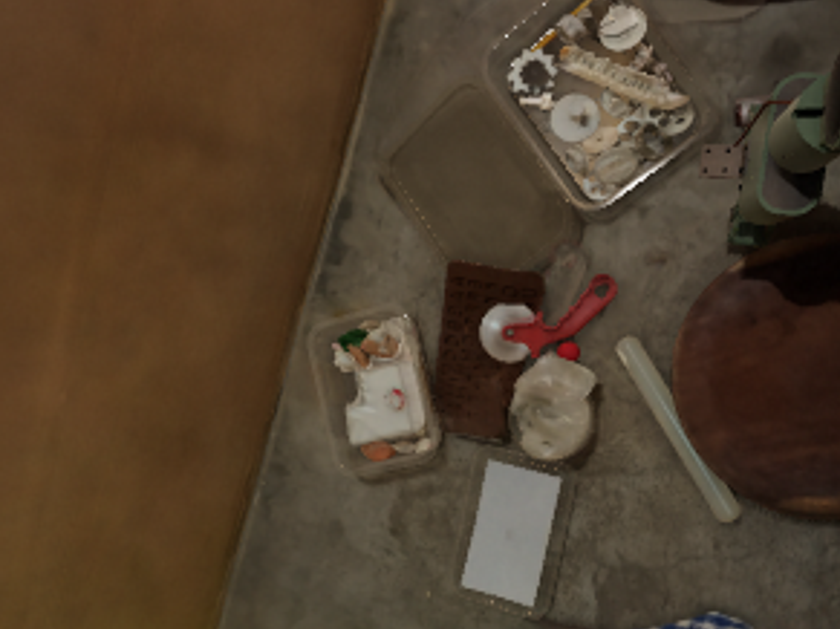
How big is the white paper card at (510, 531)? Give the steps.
Real size ≈ 16.1 cm
Opposite edges: (496, 596), (525, 468)
Size in the image = √((525 − 496)² + (596 − 468)²) = 131 px
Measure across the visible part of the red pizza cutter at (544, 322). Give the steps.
Real size ≈ 15.4 cm
Opposite edges: (482, 342), (611, 301)
Size in the image = √((611 − 482)² + (342 − 301)²) = 135 px
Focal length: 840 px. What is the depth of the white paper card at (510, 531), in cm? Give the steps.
Distance = focal length × real size / size in the image = 840 × 16.1 / 131 = 103.2 cm
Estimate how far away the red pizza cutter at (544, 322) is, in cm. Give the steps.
Distance = focal length × real size / size in the image = 840 × 15.4 / 135 = 95.8 cm
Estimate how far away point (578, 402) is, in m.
0.925
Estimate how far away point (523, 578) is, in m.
1.003
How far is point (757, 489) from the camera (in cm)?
86.4
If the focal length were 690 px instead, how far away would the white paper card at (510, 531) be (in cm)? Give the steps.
Distance = focal length × real size / size in the image = 690 × 16.1 / 131 = 84.8 cm
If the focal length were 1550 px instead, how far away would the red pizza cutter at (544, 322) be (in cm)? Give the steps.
Distance = focal length × real size / size in the image = 1550 × 15.4 / 135 = 176.8 cm
